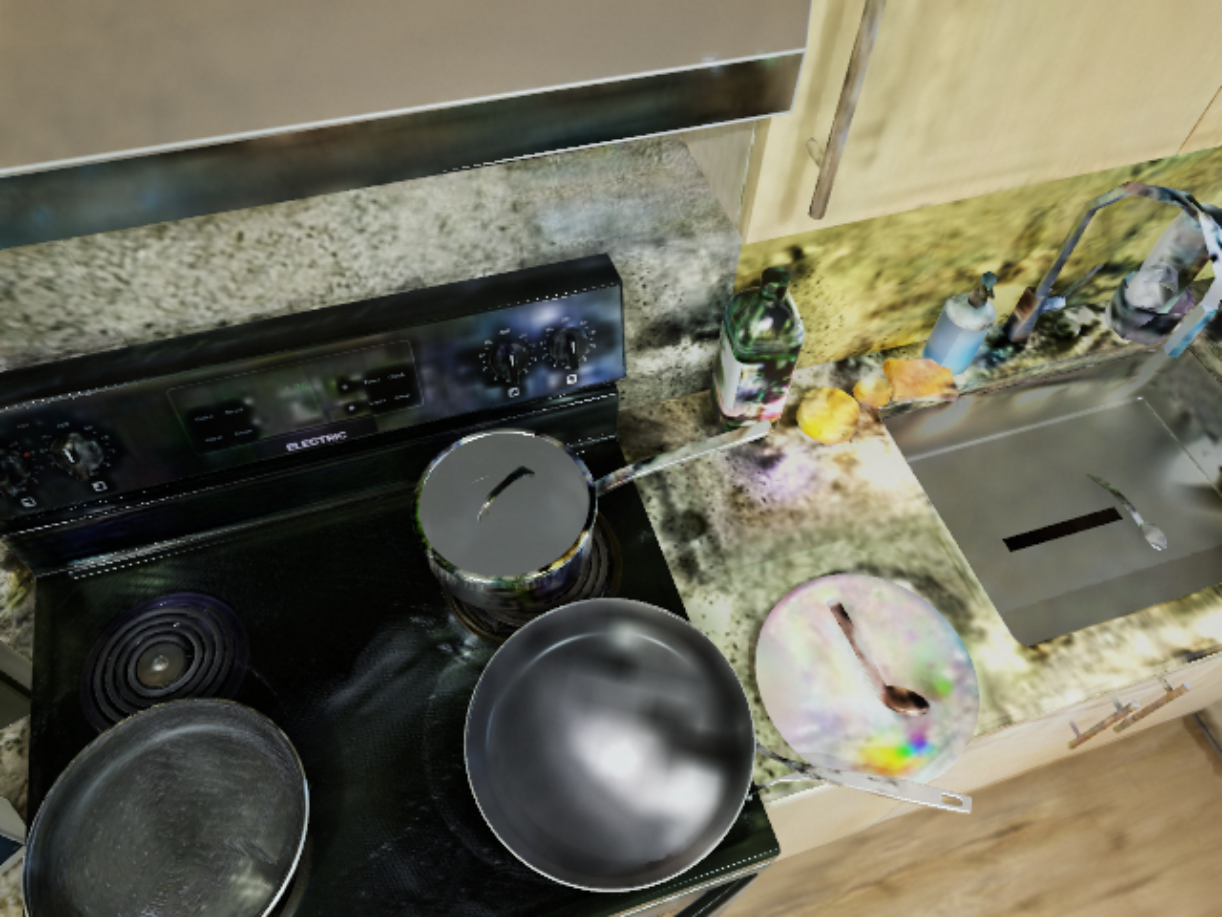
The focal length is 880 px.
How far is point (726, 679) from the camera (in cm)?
100.7
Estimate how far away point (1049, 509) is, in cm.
148.4
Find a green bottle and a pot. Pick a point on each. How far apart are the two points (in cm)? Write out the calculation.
Green bottle: pixel (768, 331), depth ≈ 114.5 cm
Pot: pixel (541, 591), depth ≈ 104.8 cm
Difference across the image ≈ 43.1 cm
Depth difference = 114.5 - 104.8 = 9.7 cm
Distance = sqrt(difference across the image^2 + depth difference^2) = sqrt(43.1^2 + 9.7^2) = 44.2 cm
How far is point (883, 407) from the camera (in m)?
1.366
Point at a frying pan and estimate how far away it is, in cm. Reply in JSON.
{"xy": [650, 744], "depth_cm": 99.4}
